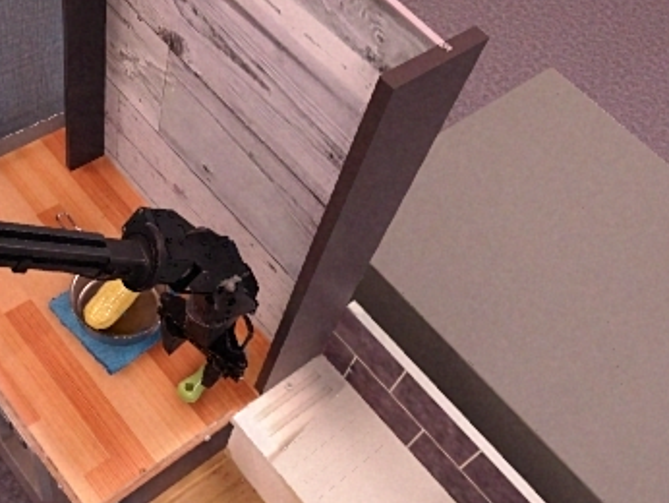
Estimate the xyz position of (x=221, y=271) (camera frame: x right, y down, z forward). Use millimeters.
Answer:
(-83, 15, 567)

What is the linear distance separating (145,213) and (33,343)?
0.278m

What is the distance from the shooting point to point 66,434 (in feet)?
2.281

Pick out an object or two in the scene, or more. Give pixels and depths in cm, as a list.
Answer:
- blue cloth (118, 356): 74.6 cm

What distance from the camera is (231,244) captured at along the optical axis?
1.956 ft

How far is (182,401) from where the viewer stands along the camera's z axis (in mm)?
745

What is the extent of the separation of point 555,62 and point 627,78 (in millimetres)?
190

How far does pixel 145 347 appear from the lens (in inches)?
29.91

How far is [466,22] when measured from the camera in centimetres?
210.1

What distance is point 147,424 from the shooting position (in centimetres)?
72.2

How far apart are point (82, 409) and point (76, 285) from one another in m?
0.125

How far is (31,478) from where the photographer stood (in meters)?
0.943

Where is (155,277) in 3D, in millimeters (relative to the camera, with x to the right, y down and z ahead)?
(-121, 18, 522)

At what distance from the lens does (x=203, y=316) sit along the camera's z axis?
62.5 cm
